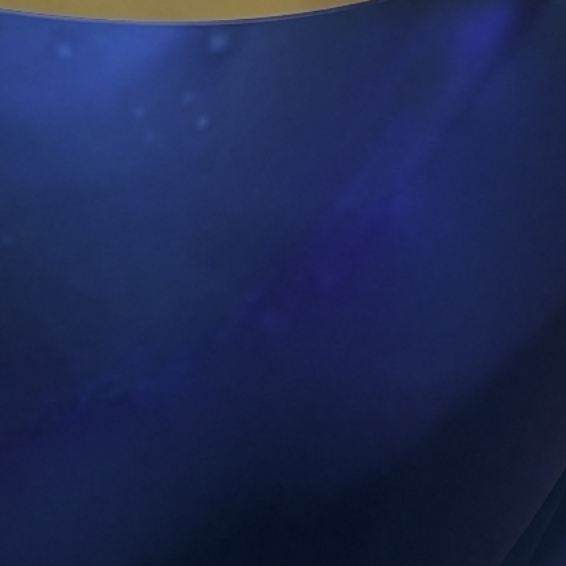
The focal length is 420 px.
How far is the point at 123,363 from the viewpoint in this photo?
0.086m

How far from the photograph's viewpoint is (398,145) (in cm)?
6.2

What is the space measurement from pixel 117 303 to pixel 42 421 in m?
0.027

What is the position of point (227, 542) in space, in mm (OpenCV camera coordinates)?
(-14, 60, 100)

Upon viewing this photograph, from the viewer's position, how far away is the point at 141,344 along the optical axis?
3.40 inches

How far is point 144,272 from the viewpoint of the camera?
3.25 inches

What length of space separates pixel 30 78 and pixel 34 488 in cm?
7.6

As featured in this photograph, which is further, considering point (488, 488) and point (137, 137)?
point (137, 137)

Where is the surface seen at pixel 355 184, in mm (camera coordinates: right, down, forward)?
(11, -16, 68)

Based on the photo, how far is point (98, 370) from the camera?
8.4 cm

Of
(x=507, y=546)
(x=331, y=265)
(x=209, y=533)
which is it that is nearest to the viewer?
(x=507, y=546)

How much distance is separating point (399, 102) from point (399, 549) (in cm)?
6.2

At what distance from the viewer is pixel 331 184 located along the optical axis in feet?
0.234

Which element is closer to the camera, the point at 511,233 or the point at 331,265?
the point at 511,233

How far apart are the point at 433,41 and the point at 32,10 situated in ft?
1.818

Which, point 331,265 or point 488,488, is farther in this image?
point 331,265

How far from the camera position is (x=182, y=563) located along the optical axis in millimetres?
102

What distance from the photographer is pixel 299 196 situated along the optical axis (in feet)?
0.247

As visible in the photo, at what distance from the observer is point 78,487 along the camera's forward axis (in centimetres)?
8.6

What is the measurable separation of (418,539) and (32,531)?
0.236 ft

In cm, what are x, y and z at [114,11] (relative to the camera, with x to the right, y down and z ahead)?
(-20.0, -32.2, 46.4)

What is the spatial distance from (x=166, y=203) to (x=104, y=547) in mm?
78

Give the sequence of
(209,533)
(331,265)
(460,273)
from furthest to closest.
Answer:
(209,533) → (331,265) → (460,273)
